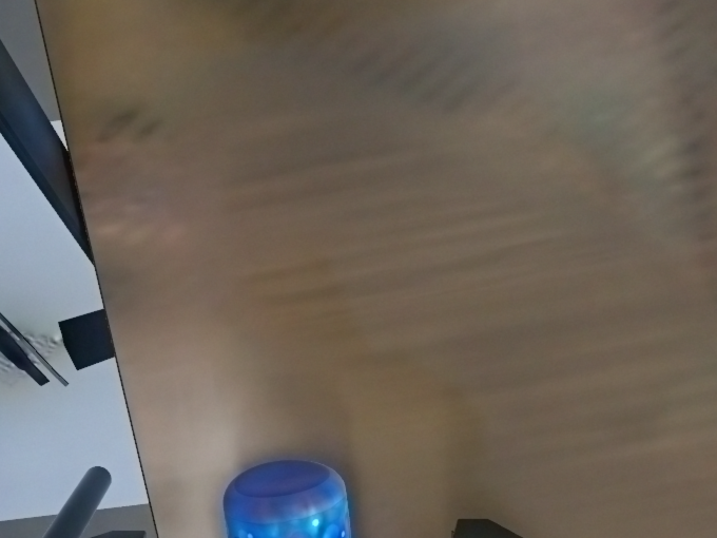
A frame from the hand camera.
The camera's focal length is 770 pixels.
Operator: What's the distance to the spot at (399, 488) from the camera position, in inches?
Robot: 5.8 in.
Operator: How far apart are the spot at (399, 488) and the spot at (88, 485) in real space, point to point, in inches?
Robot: 29.9 in.
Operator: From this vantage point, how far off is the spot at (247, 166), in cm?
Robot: 13.6 cm.
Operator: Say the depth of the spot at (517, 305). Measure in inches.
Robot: 5.7 in.
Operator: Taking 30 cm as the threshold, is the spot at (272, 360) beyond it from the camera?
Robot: No.
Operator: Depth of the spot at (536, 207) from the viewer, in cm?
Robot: 14.2 cm.
